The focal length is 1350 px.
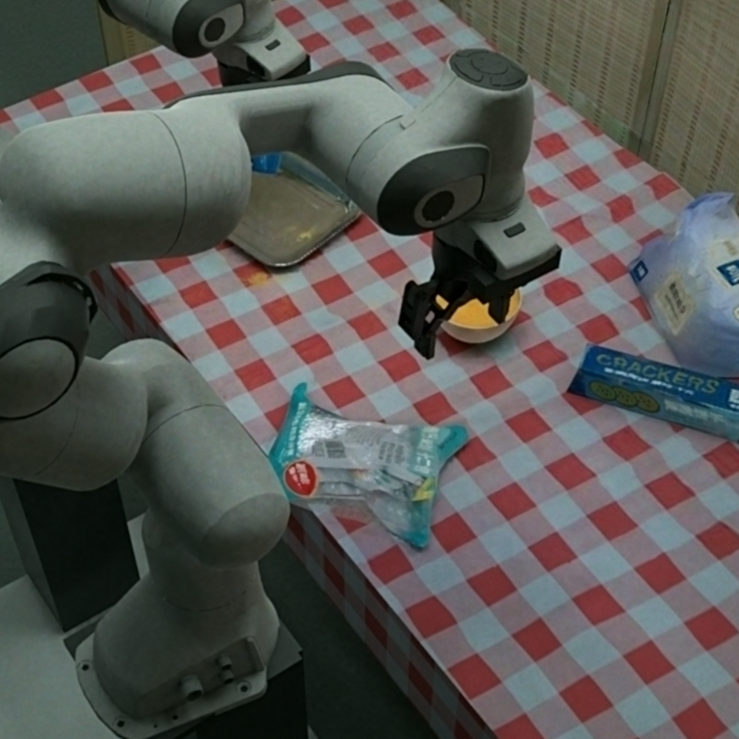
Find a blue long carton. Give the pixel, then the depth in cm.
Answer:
(704, 395), 166.4 cm

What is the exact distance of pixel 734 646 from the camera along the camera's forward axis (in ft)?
4.90

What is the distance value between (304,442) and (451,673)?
33.3cm

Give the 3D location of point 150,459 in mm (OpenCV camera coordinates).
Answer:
(-192, 79, 1189)

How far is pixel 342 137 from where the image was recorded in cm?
115.5

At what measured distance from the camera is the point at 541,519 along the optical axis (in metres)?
1.60

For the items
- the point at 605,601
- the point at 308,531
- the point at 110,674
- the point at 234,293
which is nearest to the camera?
the point at 110,674

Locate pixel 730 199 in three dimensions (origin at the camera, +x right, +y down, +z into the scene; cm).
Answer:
(49.1, -23.1, 183.8)

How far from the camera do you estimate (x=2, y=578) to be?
2.40m

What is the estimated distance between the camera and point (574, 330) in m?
1.80

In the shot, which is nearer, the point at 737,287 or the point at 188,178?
the point at 188,178

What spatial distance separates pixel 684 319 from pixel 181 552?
2.691 ft

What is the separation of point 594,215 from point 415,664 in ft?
2.41

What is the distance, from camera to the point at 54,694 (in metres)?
2.06

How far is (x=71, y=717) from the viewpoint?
2033 millimetres

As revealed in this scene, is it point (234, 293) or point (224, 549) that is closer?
point (224, 549)

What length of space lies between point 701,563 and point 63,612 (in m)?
1.01

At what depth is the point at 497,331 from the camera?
1.74 meters
